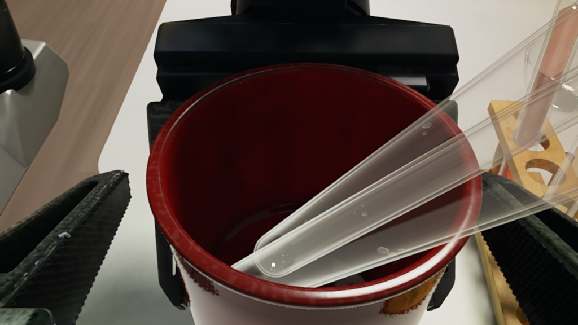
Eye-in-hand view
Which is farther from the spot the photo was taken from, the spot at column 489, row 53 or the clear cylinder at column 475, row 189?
The spot at column 489, row 53 is further.
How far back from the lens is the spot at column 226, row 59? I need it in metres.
The depth is 0.161m.
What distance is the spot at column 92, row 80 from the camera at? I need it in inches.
Estimated at 70.4in.
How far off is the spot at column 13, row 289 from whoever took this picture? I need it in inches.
Depth: 3.0in.
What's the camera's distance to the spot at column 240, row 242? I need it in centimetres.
About 17.8cm.
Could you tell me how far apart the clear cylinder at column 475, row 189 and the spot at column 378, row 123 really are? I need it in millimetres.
I'd say 73mm.
